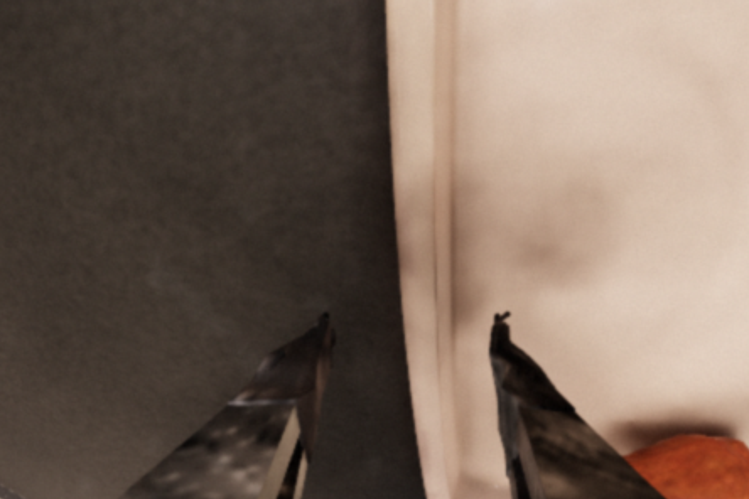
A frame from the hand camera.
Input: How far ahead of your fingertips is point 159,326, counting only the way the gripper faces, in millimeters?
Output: 12mm
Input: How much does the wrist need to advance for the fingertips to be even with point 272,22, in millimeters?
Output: 11mm
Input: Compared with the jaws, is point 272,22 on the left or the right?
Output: Left
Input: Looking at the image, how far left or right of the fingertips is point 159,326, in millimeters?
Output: Left: 64mm
